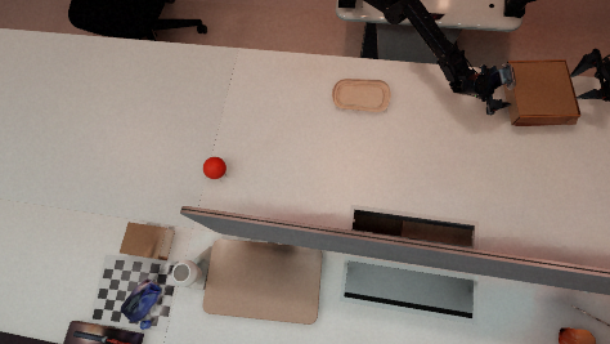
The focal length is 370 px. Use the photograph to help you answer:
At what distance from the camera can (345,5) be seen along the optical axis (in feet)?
4.65

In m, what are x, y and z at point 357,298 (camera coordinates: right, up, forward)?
(0.156, -0.377, 1.096)

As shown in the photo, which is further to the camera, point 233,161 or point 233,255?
point 233,161

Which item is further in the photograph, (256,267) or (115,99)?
(115,99)

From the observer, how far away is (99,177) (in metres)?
1.31

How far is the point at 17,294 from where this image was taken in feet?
3.96

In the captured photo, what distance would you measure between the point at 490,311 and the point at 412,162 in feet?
1.61

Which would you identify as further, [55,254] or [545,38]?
[545,38]

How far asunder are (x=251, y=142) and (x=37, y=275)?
82.4 cm

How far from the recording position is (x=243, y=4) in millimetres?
2436

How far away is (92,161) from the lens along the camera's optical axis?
1.33 meters

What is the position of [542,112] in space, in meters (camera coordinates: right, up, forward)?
(0.738, 0.184, 1.132)

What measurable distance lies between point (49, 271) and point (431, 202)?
126.5 centimetres

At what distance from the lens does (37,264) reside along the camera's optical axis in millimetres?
1233

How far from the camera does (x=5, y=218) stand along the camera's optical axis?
1.30 meters

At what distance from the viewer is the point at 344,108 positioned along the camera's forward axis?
1.28m

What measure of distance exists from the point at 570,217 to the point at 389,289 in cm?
59.4

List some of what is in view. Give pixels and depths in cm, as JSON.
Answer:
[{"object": "small carton", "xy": [133, 244], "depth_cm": 115.2}, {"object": "blue packet", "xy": [135, 309], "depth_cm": 111.2}, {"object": "dark case", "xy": [67, 342], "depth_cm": 111.2}, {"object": "beige lid", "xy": [360, 94], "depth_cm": 129.3}, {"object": "white vase", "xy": [180, 276], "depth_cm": 111.9}, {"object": "checked sheet", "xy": [112, 286], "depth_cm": 118.2}]
